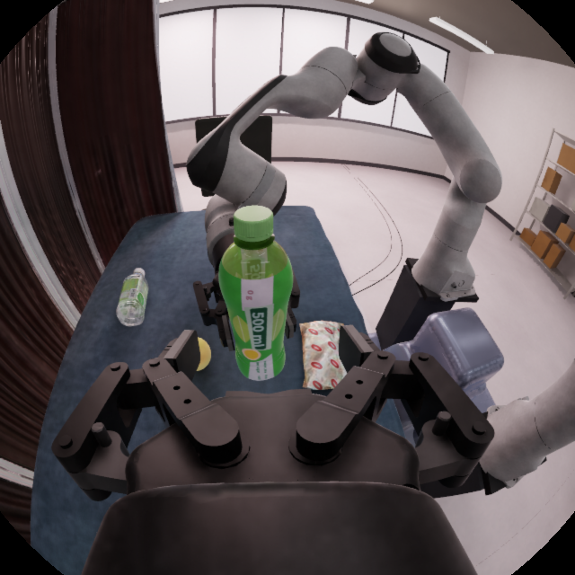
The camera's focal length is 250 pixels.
Tell me the distance from the viewpoint to the clear plastic bottle near (131, 297). Use inches. Number only.
18.7

The green drink bottle near (260, 337) or the spot at pixel (27, 386), farther from camera?
spot at pixel (27, 386)

Next, the distance between the green drink bottle near (260, 337) and the clear plastic bottle near (131, 297). Use inches. Number only.
15.6

Compare the spot at pixel (107, 504) with the spot at pixel (500, 364): which one is closer to the camera?
spot at pixel (107, 504)

For this image, determine the depth of the spot at pixel (437, 86). Use inches. Number only.
13.5

For this image, is the camera closer to the spot at pixel (385, 409) or not, when compared with the spot at pixel (234, 238)? Yes or no?
no

Compute the depth of the spot at pixel (154, 201) in camera coordinates. Use inches. Number only.
35.0

Estimate how far the spot at pixel (437, 86) lies from the spot at pixel (500, 364) in the physical scene. Use inches. Number only.
25.7

